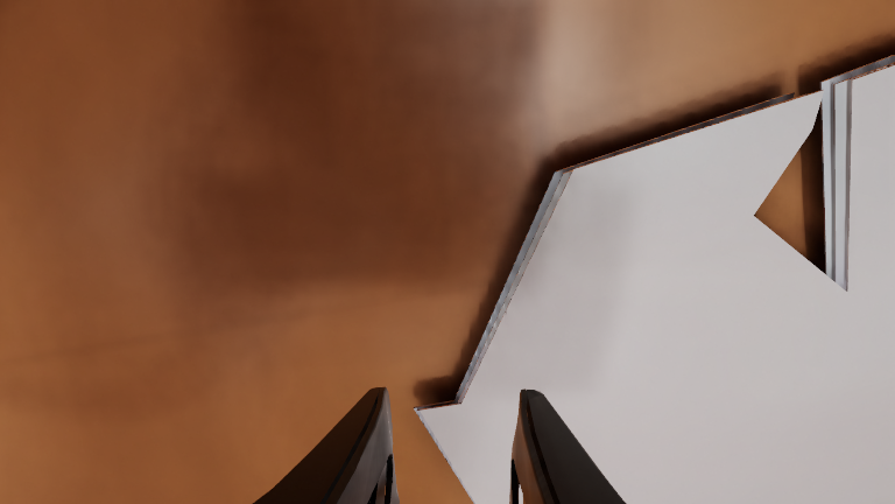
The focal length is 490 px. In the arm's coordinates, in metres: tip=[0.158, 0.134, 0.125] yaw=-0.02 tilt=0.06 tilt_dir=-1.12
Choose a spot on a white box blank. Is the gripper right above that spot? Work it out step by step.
White box blank: at (543, 202)
Going straight down, the gripper lands at: (451, 272)
Gap right in the image ~ 0.024 m
Gap up in the image ~ 0.024 m
Image right, in the arm's axes = (cos(yaw), sin(yaw)) = (cos(-0.02), sin(-0.02)) = (1.000, -0.020)
Image up, in the arm's axes = (-sin(yaw), cos(yaw)) = (0.020, 1.000)
Move = gap right * image right + gap up * image up = 0.024 * (1.000, -0.020) + 0.024 * (0.020, 1.000) = (0.024, 0.024) m
New position = tip + move = (0.158, 0.134) + (0.024, 0.024) = (0.182, 0.158) m
Distance to move = sqrt(0.024**2 + 0.024**2) = 0.034 m
Lined up (within 0.02 m)? 0.034 >= 0.02, so no
